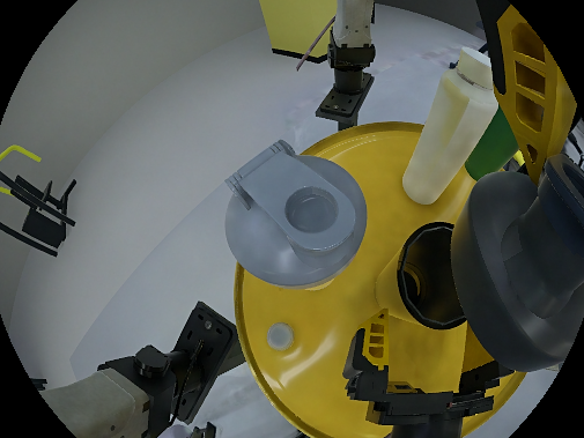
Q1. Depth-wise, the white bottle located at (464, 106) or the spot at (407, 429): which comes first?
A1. the spot at (407, 429)

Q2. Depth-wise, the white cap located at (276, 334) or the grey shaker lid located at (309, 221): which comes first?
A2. the grey shaker lid

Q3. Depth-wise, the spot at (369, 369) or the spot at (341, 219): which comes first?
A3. the spot at (341, 219)

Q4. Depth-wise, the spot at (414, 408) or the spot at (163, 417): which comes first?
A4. the spot at (414, 408)

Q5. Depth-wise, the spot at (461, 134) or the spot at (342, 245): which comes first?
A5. the spot at (342, 245)

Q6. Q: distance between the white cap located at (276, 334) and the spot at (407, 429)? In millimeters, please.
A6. ~194 mm

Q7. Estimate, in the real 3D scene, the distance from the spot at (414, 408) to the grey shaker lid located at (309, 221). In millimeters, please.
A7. ~137 mm

